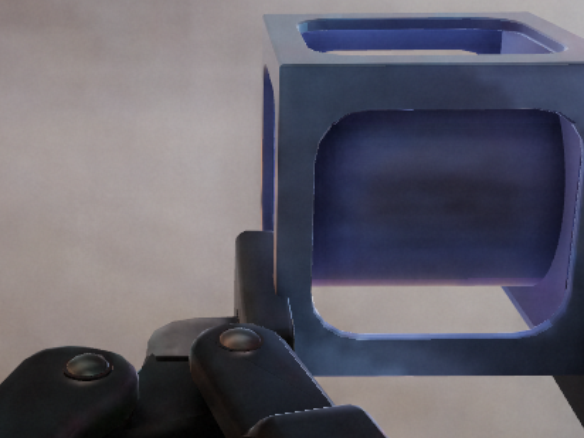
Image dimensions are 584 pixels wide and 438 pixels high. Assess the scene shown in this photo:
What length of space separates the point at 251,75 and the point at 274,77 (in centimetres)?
8.5

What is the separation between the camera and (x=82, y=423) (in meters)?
0.108

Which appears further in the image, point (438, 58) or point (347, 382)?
point (347, 382)

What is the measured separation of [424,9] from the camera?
0.728 feet

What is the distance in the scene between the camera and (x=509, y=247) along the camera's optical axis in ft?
0.488

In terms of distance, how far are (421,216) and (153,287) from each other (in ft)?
0.359

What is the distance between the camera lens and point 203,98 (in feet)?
0.741

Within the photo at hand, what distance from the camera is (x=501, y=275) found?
0.154 m

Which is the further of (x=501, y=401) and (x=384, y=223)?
(x=501, y=401)

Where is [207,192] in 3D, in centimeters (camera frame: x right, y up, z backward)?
(-1.9, 0.6, -23.4)

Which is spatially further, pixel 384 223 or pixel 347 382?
pixel 347 382

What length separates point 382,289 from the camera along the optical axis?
245mm

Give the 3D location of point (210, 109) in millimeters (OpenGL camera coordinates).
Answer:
(-18, 24, -227)

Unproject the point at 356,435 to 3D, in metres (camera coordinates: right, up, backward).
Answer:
(0.006, -0.020, -0.099)

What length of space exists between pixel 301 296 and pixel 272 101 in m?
0.042

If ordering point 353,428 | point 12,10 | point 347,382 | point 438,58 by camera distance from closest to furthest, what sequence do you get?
point 353,428
point 438,58
point 12,10
point 347,382

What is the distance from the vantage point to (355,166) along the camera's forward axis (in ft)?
0.470

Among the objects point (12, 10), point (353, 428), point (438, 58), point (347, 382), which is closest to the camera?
point (353, 428)

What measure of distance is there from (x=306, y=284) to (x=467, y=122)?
0.032 m

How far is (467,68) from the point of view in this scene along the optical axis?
0.132 meters

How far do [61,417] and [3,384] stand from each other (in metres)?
0.010

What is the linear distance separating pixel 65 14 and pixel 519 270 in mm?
115

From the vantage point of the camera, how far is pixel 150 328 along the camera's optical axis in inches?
9.64
